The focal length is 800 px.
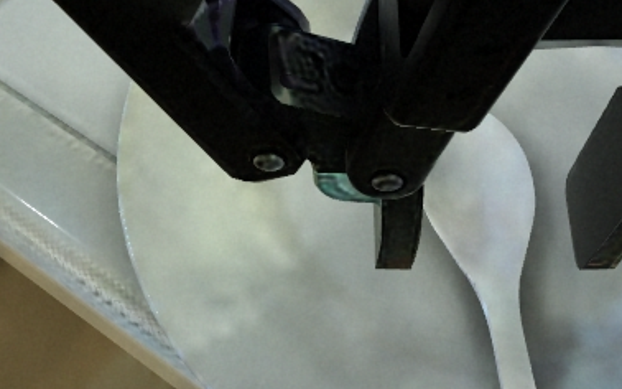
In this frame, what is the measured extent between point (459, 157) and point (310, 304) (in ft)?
0.214

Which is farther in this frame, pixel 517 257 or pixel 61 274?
pixel 61 274

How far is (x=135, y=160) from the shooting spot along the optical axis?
22.7 cm

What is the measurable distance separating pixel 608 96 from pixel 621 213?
122mm

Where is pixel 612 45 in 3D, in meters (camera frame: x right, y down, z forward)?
(0.038, -0.019, 0.100)

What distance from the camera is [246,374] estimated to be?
7.80 inches

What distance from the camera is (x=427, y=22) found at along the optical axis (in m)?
0.091

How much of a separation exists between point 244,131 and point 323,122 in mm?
14

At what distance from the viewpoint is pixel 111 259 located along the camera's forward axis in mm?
238

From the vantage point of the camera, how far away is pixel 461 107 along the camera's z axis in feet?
0.325

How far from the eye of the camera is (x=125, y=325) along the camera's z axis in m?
0.237

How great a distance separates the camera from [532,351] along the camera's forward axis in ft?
0.700

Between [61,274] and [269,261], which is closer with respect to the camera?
[269,261]

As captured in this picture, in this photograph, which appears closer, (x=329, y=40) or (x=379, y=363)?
(x=329, y=40)

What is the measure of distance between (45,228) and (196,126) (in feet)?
0.493

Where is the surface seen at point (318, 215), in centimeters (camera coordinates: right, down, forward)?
(0.2, 0.6, 23.5)

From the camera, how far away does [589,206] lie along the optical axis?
15.7cm
